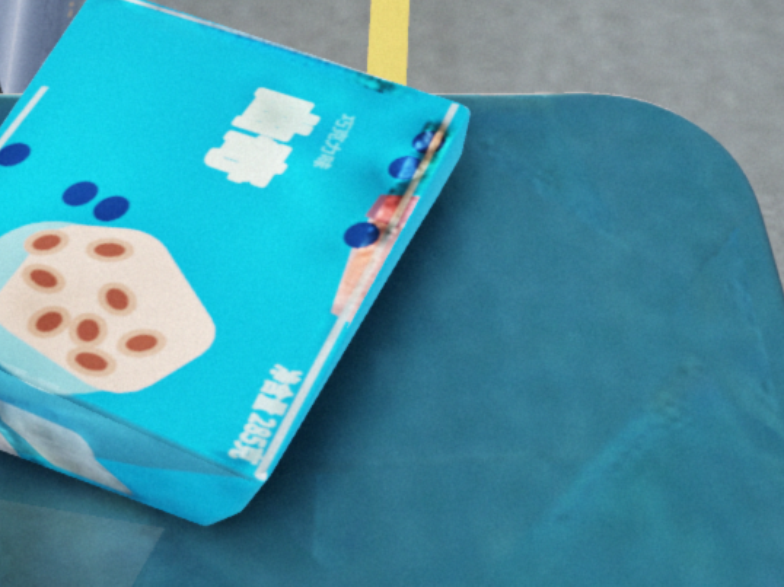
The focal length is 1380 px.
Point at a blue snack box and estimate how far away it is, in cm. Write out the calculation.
Position in the image: (146, 149)
Edges: (32, 461), (282, 45)
Size in the image = √((282 - 32)² + (461 - 45)²) = 485 px
Actual size ≈ 16.8 cm
Distance = focal length × actual size / size in the image = 1380 × 16.8 / 485 = 47.8 cm
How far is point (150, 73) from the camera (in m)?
0.491
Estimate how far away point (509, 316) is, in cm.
49.9
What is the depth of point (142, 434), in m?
0.407
